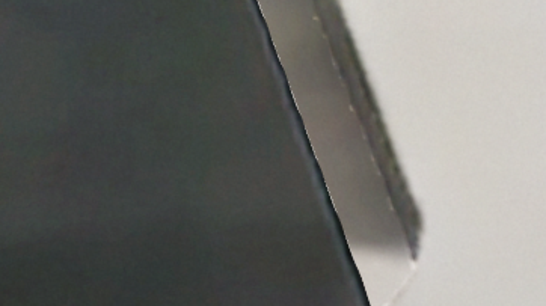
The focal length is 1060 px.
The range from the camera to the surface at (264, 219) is 17.4 cm.
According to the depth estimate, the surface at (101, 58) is 18.0 cm from the camera.
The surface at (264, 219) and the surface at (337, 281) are 1.5 cm apart.
